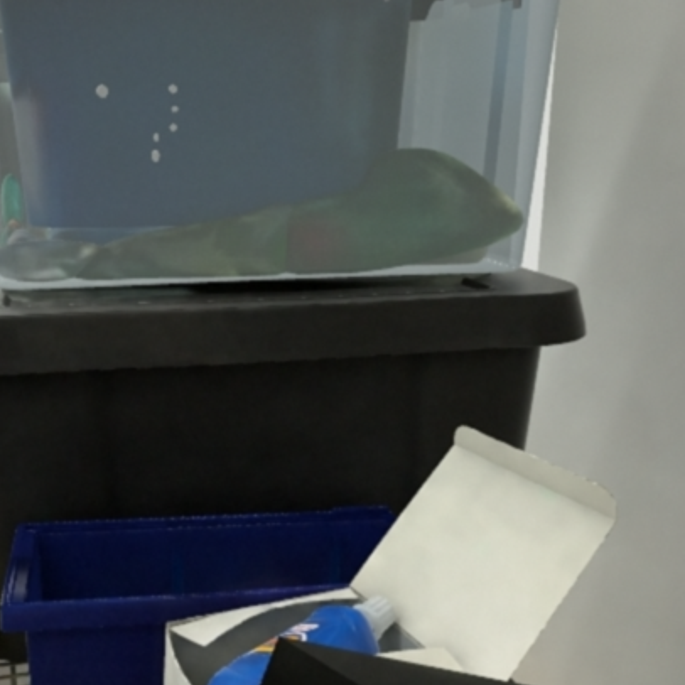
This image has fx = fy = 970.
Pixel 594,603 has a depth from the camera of 1655 mm.
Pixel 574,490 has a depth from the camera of 551 mm.
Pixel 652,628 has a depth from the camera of 1516 mm.
